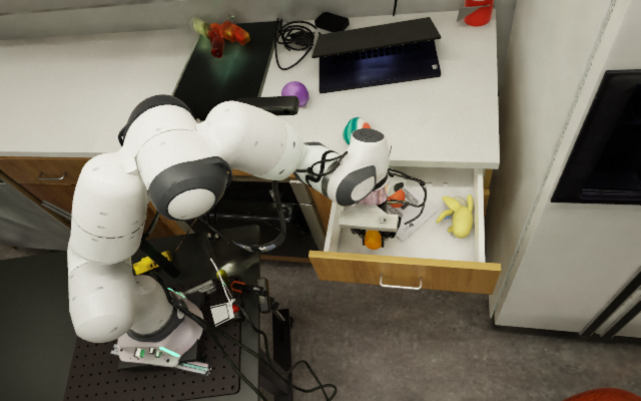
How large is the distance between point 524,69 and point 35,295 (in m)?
1.544

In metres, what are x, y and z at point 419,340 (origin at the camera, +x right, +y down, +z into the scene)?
(0.393, 0.556, 1.795)

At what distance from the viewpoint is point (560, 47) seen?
2.944 ft

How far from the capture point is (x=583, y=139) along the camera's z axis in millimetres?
803

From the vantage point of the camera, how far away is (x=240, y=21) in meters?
1.653

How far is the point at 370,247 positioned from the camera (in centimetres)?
119.0

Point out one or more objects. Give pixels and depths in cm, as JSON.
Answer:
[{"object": "yellow toy", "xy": [464, 220], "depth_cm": 119.0}, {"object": "red cylinder", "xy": [479, 8], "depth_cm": 136.0}]

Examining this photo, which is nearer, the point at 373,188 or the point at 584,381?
the point at 373,188

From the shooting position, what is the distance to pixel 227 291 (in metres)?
1.135

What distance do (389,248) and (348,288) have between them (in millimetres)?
779

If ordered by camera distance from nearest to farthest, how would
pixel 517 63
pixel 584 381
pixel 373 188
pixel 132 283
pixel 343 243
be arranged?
1. pixel 132 283
2. pixel 373 188
3. pixel 343 243
4. pixel 517 63
5. pixel 584 381

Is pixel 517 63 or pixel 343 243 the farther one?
pixel 517 63

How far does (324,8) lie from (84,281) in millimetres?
1181

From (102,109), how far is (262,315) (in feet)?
3.431

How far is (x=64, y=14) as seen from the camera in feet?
5.771

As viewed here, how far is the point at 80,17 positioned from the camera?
175.9cm

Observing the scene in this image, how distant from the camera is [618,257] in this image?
1.130 meters

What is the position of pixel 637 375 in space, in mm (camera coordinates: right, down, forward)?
(1118, 616, 1590)
